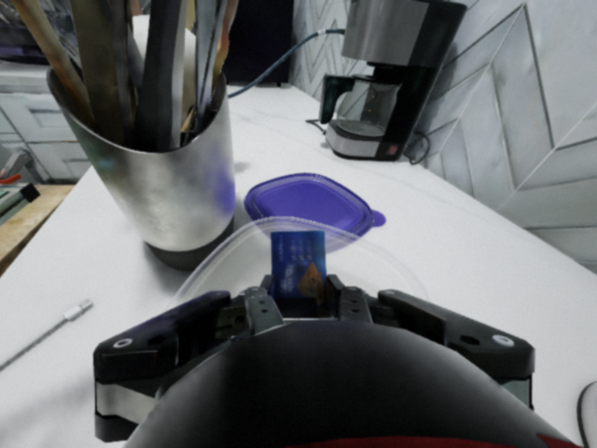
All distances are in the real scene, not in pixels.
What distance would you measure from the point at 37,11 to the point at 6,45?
56.40 inches

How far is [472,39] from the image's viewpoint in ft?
1.21

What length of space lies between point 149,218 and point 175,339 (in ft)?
0.37

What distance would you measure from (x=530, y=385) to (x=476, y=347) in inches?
0.89

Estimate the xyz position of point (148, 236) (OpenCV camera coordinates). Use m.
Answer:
(-0.123, 0.010, 0.167)

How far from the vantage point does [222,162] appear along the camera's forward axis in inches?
6.35

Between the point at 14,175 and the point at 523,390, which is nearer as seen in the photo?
the point at 523,390

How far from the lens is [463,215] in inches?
13.84

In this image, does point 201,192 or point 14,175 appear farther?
point 14,175

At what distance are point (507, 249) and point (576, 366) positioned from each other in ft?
0.48

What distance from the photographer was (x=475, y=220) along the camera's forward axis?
343mm

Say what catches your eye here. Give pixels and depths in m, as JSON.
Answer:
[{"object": "wooden spoon", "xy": [62, 68], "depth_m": 0.128}, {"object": "black utensil", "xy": [159, 63], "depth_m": 0.093}, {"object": "coffee maker", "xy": [399, 38], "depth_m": 0.338}]

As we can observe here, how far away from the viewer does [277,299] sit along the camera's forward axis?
0.15m

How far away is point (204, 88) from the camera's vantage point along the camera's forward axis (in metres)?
0.11

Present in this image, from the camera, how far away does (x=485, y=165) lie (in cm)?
37.5

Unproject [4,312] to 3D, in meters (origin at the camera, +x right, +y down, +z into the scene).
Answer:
(-0.238, 0.071, 0.162)

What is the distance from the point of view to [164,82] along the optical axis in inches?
4.05

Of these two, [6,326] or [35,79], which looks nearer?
[6,326]
